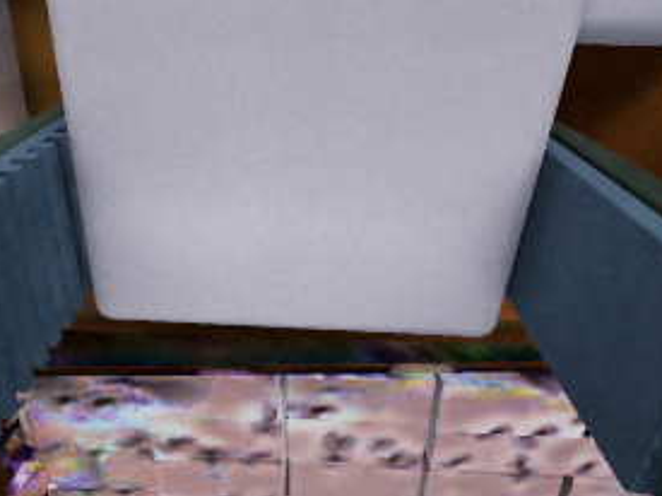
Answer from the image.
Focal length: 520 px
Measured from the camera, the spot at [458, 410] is 25 centimetres away.
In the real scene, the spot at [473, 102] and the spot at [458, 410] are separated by 21 centimetres, point to point.
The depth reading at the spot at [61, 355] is 23 centimetres.
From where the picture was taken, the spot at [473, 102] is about 7 centimetres away.
